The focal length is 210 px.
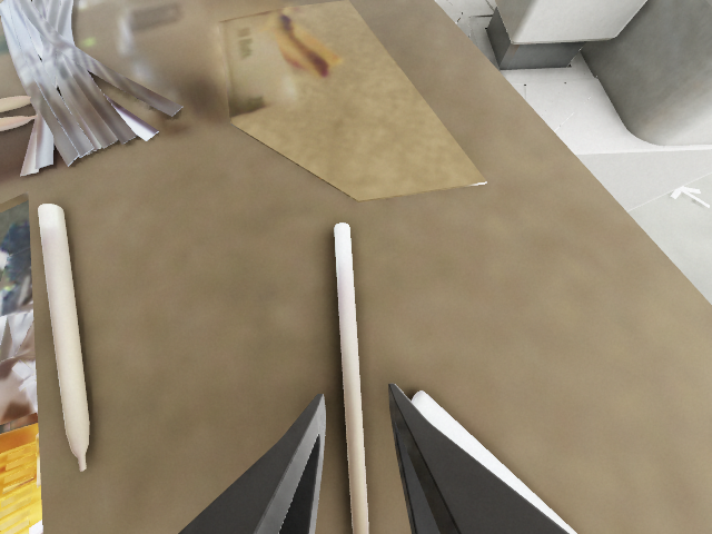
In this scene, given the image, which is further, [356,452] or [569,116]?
[569,116]

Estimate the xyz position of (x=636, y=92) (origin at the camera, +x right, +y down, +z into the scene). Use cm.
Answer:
(40.1, -24.8, 29.9)

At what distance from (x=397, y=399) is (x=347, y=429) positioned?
6.0 centimetres

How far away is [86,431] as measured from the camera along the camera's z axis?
0.124m

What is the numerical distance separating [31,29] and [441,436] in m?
0.578

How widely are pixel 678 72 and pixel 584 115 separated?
0.079 meters

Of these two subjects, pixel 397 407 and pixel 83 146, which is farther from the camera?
pixel 83 146

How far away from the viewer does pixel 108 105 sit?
0.691 feet

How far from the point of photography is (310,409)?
8.2 centimetres

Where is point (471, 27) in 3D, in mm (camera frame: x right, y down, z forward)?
(218, -454, 397)

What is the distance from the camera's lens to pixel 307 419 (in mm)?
75

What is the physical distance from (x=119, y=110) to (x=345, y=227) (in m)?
0.269

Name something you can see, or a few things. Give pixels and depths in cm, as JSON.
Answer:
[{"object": "flat strip", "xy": [67, 147], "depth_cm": 19.4}, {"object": "thin candle", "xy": [67, 339], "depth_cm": 13.7}]

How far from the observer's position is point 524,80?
13.92 inches

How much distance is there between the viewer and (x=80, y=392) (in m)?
0.130

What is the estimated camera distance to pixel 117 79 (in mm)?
219

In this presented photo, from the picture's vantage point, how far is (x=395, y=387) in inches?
3.59

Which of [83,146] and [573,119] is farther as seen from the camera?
[573,119]
